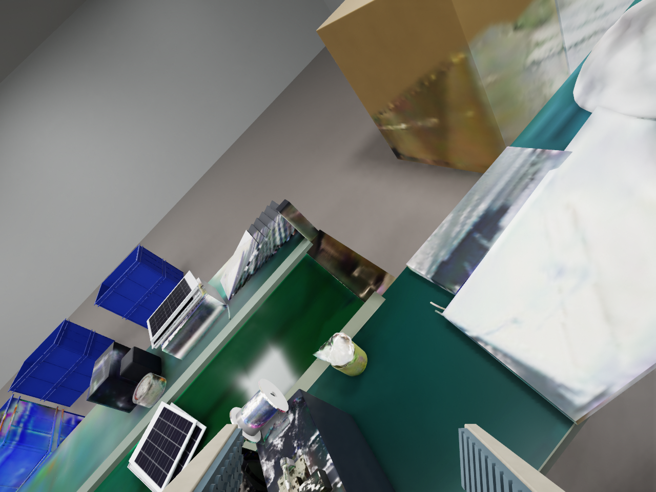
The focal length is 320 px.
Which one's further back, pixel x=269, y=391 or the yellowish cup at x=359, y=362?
The farther one is the yellowish cup at x=359, y=362.
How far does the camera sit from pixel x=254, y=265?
Looks like 49.1 inches.
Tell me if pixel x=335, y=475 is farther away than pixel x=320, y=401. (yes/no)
no
